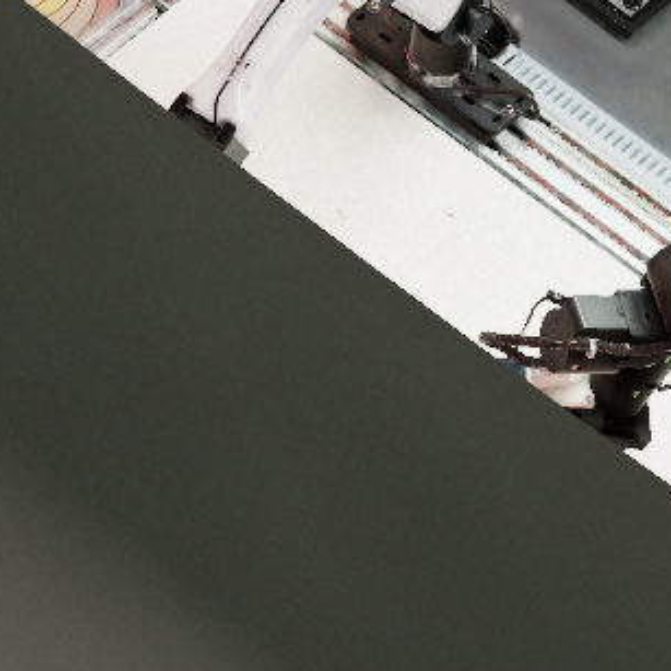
Tell me how far into the scene the surface at (318, 269) sits, measured from the camera. Give it in meters.
Answer: 2.47 meters.
Judge whether the surface at (199, 42) lies more than 8 meters away from the camera.
Answer: Nope.
Quick one: depth of the surface at (492, 654) (meters)?
Answer: 2.65 meters.
Estimate the distance from the camera to the surface at (269, 573). Give it in meters.
Answer: 2.81 meters.
what depth is the surface at (173, 171) at
Give it in meters.
Answer: 2.52 meters.
Depth check: which is nearer the camera, the surface at (296, 147) or the surface at (331, 352)?
Answer: The surface at (331, 352).
